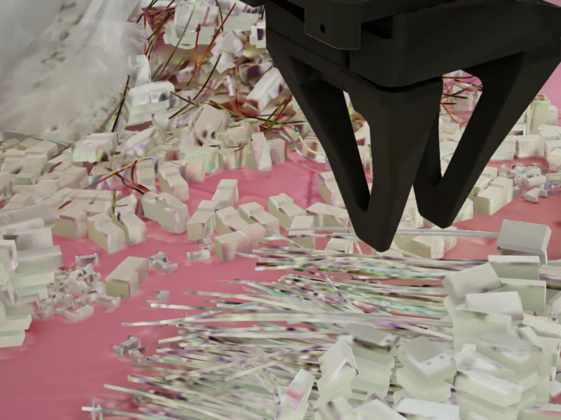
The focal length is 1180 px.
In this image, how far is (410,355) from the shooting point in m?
0.401

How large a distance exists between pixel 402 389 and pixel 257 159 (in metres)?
0.278

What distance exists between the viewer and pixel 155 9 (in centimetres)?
84.4

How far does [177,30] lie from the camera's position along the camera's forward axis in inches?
30.30

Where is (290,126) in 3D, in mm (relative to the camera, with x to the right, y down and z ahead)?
(6, -50, 710)

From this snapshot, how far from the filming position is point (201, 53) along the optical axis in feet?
2.581

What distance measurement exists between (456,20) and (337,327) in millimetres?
189

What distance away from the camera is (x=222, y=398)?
43.7 centimetres

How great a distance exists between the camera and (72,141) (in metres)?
0.706

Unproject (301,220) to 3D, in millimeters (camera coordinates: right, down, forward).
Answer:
(10, 5, 593)

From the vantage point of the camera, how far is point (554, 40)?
36.3 cm

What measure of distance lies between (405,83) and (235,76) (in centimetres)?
42.7

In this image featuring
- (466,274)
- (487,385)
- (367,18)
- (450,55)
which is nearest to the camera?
(367,18)

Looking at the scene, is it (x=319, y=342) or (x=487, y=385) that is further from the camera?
(x=319, y=342)

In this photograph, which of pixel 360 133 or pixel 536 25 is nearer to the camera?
pixel 536 25

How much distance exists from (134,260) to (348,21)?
27.0 centimetres

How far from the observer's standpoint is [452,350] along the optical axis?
41.9 cm

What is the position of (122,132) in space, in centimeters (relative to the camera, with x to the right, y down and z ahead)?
(-9.6, -4.7, 71.8)

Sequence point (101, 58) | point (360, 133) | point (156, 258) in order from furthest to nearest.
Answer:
point (101, 58) > point (360, 133) > point (156, 258)

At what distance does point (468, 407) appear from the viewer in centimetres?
40.1

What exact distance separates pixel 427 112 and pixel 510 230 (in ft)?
0.549

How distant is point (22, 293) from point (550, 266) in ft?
0.734

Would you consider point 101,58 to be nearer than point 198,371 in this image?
No
